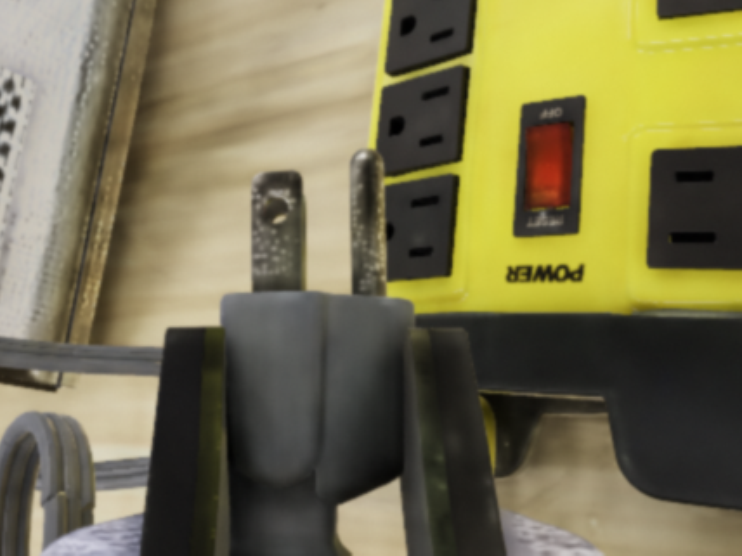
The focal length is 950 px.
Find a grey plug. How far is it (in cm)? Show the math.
Pixel: (349, 352)
Edges: (225, 352), (403, 352)
Size in the image = 403 - 225 = 178 px
Physical size ~ 2.2 cm
Distance = focal length * physical size / size in the image = 950 * 2.2 / 178 = 11.7 cm
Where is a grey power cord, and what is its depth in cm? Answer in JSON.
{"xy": [35, 444], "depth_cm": 18.9}
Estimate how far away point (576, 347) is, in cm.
19.9
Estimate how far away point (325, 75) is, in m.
0.332
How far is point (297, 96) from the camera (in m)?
0.338
